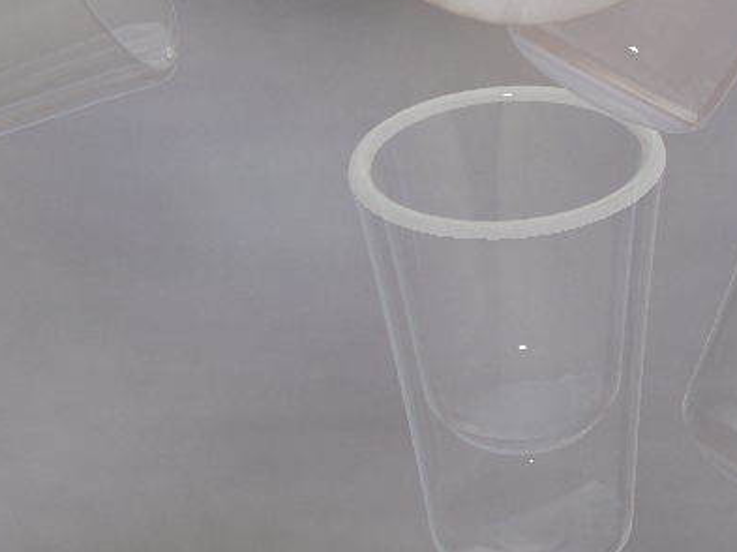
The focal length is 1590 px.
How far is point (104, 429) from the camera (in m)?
0.195
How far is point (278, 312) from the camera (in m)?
0.192
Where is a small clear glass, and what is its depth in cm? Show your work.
Pixel: (460, 216)
Edges: (386, 324), (644, 348)
Size in the image = sqrt((644 - 386)^2 + (348 - 324)^2) = 259 px
Actual size: about 2.8 cm
Depth = focal length * actual size / size in the image = 1590 * 2.8 / 259 = 17.2 cm
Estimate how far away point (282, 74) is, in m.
0.181
